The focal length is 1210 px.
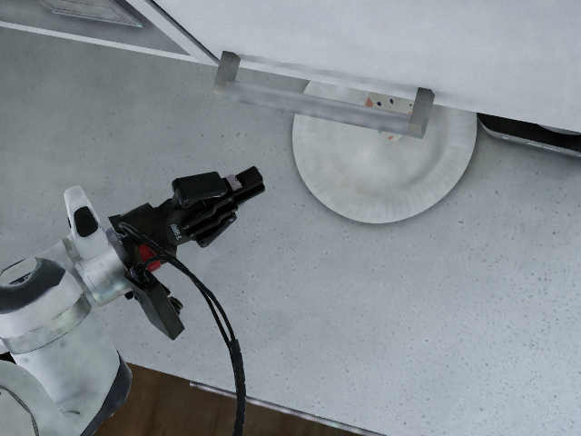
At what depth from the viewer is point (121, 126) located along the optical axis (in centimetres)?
157.5

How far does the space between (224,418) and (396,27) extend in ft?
5.739

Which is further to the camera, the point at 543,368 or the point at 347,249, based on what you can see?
the point at 347,249

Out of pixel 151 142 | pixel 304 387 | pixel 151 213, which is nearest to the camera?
pixel 151 213

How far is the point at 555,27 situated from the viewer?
67.7cm

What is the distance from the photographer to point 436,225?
4.696ft

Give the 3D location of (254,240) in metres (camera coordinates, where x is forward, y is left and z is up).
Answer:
(1.494, 0.044, -0.027)

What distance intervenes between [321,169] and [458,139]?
171 mm

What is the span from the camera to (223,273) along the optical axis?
149.8 centimetres

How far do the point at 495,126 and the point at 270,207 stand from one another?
0.295 meters

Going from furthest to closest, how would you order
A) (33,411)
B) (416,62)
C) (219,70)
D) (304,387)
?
(304,387) → (33,411) → (219,70) → (416,62)

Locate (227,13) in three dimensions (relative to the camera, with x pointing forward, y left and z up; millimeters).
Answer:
(837, 44, 141)

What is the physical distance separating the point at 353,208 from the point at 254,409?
1.042m

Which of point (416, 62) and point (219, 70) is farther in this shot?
point (219, 70)

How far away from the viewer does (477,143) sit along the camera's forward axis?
1.434 meters

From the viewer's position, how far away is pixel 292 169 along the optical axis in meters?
1.496

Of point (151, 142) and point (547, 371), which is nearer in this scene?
point (547, 371)

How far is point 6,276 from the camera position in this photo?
49.65 inches

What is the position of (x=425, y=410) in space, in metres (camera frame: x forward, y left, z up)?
(1.397, -0.155, -0.221)

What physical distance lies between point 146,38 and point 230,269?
0.540 m

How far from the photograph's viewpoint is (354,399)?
1423 mm

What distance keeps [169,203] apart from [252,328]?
222mm

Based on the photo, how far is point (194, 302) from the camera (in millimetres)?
1502
